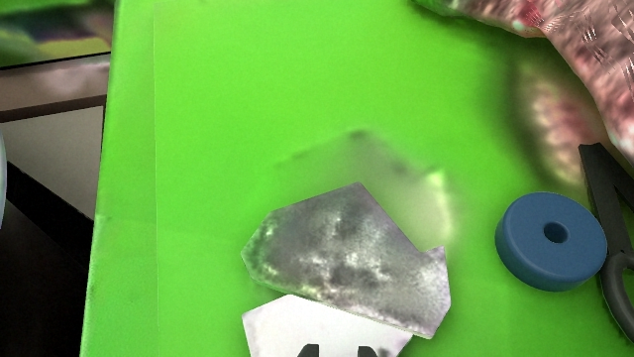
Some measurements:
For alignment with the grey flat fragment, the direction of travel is right.
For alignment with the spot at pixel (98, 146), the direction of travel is left.
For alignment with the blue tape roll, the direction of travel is right.
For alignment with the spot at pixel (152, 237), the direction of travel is left.
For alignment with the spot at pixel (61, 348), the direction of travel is left.
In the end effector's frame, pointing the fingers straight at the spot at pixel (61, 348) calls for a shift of 5.4 inches to the left and 3.4 inches down.
